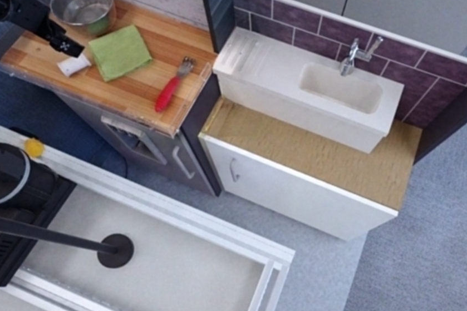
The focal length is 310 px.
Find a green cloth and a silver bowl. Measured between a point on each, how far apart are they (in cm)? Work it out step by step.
Green cloth: pixel (124, 54), depth: about 63.4 cm
Silver bowl: pixel (95, 10), depth: about 67.8 cm
Gap in the image plane: about 14.2 cm
Depth gap = 67.8 - 63.4 = 4.4 cm
Straight-line distance = sqrt(gap in the image plane^2 + depth gap^2) = sqrt(14.2^2 + 4.4^2) = 14.9 cm
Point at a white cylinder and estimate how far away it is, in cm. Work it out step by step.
Pixel: (67, 64)
Edges: (61, 70), (86, 57)
Apparent size = sqrt((86 - 61)^2 + (70 - 57)^2) = 28 px
True size: about 5.2 cm
Depth = focal length * true size / apparent size = 310 * 5.2 / 28 = 57.6 cm
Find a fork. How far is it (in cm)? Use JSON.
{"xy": [165, 94], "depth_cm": 59.5}
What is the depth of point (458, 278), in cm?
104.9
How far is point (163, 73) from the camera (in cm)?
62.9
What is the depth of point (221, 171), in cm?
90.4
